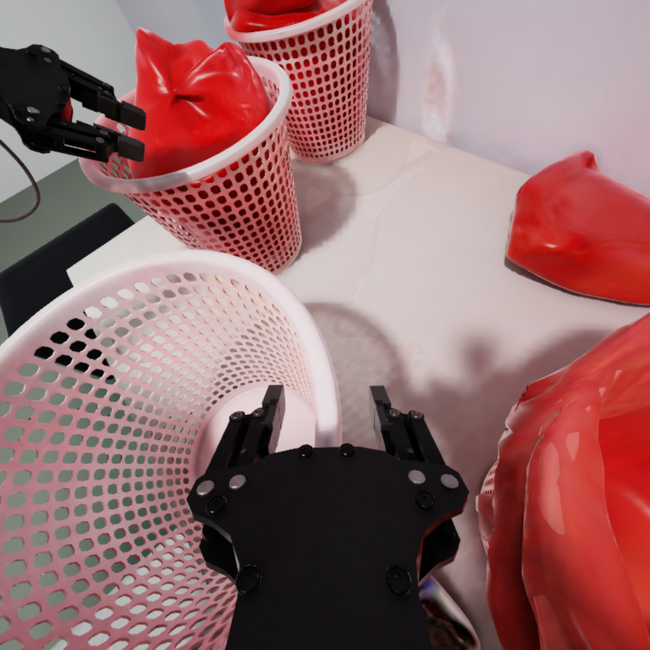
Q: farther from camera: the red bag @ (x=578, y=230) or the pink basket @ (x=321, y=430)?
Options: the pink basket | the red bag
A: the red bag
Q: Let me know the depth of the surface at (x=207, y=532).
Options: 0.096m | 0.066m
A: 0.096m
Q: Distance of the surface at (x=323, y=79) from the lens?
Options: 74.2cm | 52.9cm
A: 52.9cm
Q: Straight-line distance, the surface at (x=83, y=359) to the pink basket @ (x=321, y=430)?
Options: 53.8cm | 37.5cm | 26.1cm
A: 26.1cm
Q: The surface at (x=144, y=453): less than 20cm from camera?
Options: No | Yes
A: No
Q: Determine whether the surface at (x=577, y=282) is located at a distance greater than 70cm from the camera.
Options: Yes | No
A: No
